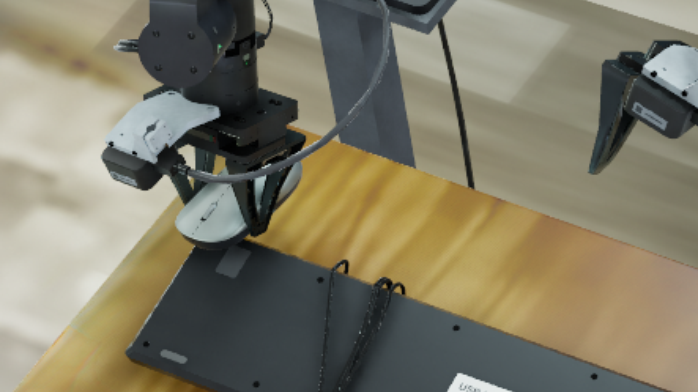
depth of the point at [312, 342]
about 3.30 m
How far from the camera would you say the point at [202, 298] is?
about 3.34 m
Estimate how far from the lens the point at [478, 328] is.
about 3.28 m
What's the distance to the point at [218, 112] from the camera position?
about 3.29 m
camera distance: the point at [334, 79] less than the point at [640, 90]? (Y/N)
N
